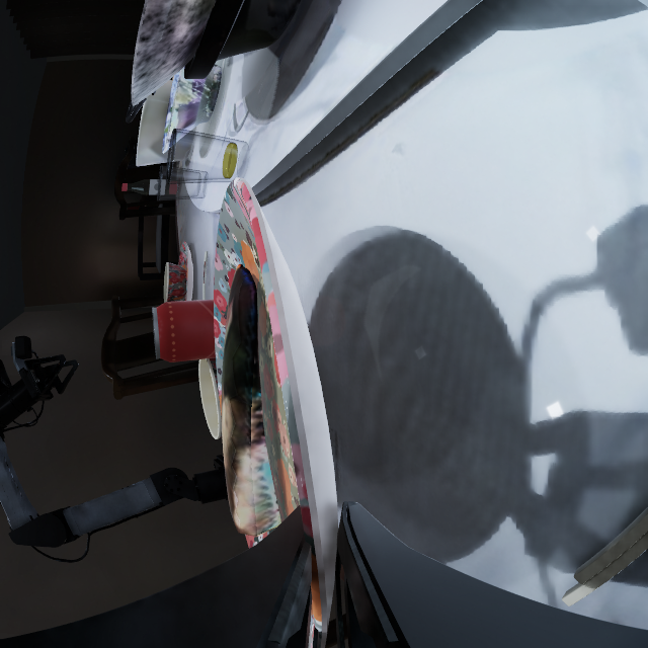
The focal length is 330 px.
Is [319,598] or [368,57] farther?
[368,57]

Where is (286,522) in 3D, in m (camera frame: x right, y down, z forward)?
(-0.008, 0.041, 0.058)

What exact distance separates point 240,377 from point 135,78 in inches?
8.19

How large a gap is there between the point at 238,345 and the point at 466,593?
114mm

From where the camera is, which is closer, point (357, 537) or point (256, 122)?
point (357, 537)

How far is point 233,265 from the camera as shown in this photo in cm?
17.8

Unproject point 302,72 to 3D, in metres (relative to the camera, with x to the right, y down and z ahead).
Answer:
(-0.015, -0.177, 0.182)

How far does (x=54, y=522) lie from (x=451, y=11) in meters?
0.752

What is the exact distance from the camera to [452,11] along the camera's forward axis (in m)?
0.085

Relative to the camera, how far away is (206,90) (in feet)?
1.236

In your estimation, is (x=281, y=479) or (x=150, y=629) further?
(x=281, y=479)

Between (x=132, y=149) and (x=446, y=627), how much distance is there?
170.5 cm

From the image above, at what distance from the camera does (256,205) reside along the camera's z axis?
73mm

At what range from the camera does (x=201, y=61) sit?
0.180 meters

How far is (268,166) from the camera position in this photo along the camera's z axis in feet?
0.773

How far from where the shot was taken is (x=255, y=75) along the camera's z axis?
26.1 centimetres

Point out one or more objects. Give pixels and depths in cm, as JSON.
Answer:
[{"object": "small clear glass", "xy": [193, 149], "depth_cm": 23.9}, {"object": "floral plate", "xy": [291, 399], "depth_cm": 5.0}, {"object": "chair", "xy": [135, 345], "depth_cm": 92.3}, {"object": "beige chopstick", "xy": [613, 553], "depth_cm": 6.4}]

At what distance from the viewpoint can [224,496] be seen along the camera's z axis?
21.43 inches
